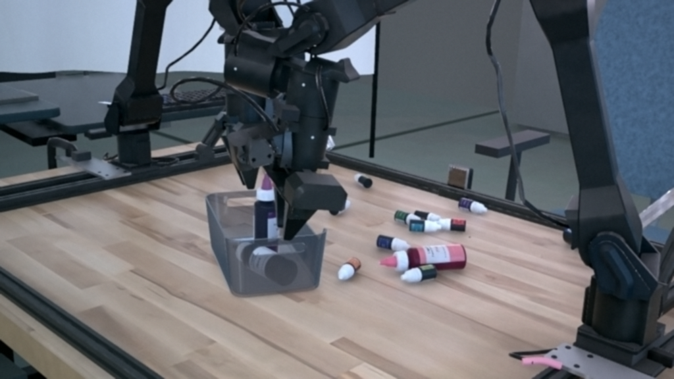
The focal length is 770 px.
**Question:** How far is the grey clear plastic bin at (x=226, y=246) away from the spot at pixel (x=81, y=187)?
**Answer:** roughly 49 cm

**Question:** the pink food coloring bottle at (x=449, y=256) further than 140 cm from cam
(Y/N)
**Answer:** N

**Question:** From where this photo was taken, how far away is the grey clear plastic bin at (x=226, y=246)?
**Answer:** roughly 94 cm

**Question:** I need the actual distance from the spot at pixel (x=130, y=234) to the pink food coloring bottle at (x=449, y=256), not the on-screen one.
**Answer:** roughly 47 cm

